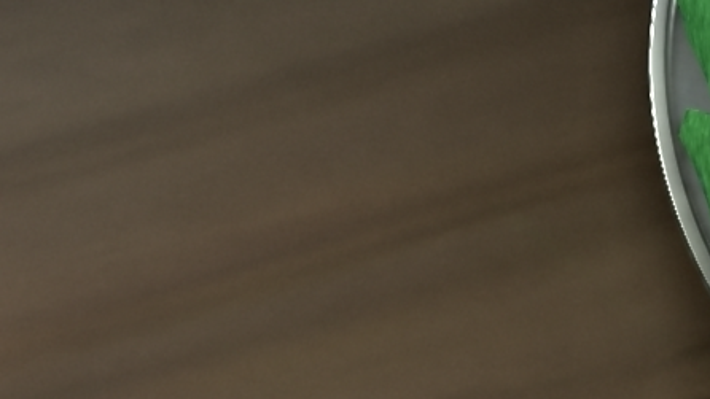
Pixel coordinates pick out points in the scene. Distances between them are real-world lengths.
Distance, the point at <440, 277> to the point at <156, 118>? Around 3.6 centimetres
Tell me how far into the scene the point at <656, 302> sits, measured from the camera. Around 66.1 centimetres
Does the gap between the lens and the point at <655, 156> exceed 50 centimetres? Yep
what depth is the point at <440, 277> at Around 66.3 centimetres
How far into the scene is the point at <604, 267>, counting from the camera? Around 66.4 centimetres
Range to the point at <529, 213>? Around 66.8 centimetres
